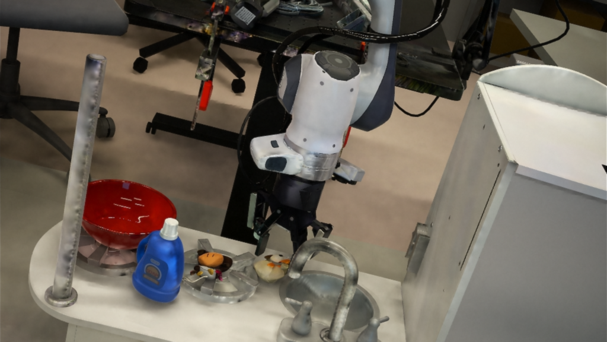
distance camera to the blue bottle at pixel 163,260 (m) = 1.22
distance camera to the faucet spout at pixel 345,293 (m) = 1.21
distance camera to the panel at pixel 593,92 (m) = 1.31
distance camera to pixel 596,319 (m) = 1.13
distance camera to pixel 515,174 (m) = 1.05
